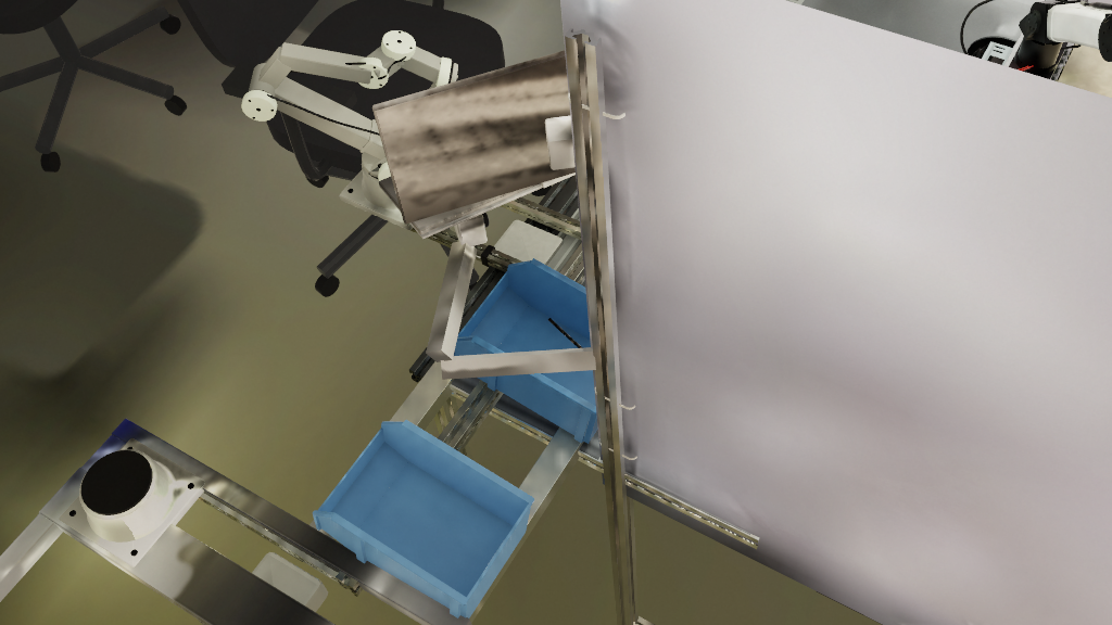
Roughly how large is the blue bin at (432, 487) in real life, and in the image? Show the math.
Physical size ≈ 24.0 cm
Edge pixels: (349, 469), (503, 564)
Apparent size = sqrt((503 - 349)^2 + (564 - 469)^2) = 181 px
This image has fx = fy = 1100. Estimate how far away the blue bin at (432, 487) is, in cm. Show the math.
Depth = focal length * physical size / apparent size = 1100 * 24.0 / 181 = 145.9 cm
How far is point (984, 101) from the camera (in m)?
0.748
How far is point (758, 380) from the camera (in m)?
1.160
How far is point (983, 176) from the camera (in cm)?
79.7
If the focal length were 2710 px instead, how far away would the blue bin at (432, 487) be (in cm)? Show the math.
Depth = focal length * physical size / apparent size = 2710 * 24.0 / 181 = 359.3 cm
